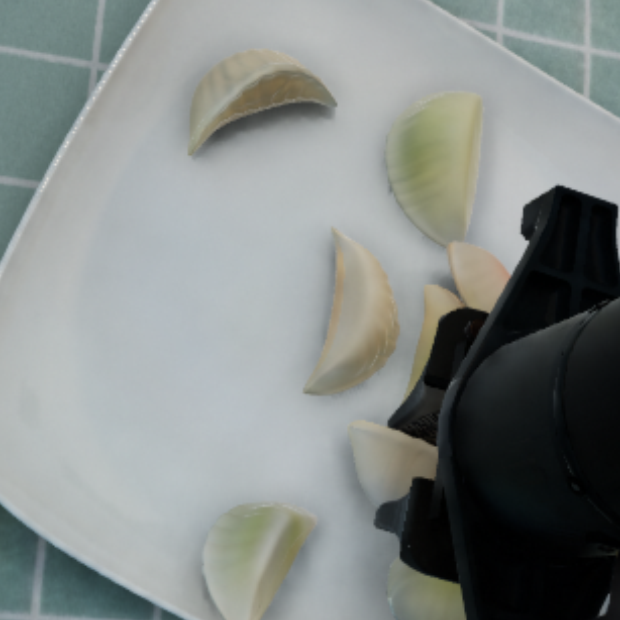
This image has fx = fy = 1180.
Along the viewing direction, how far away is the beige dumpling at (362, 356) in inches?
approx. 15.4 in
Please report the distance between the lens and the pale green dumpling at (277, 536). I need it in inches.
approx. 14.2 in
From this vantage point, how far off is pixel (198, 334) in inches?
approx. 15.5 in
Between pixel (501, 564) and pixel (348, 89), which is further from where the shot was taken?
pixel (348, 89)
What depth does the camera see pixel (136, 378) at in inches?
approx. 15.1 in
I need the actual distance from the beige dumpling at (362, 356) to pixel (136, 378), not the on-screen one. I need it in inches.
approx. 2.9 in
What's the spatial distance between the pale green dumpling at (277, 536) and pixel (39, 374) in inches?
approx. 3.6 in
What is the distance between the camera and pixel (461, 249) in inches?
approx. 16.1 in
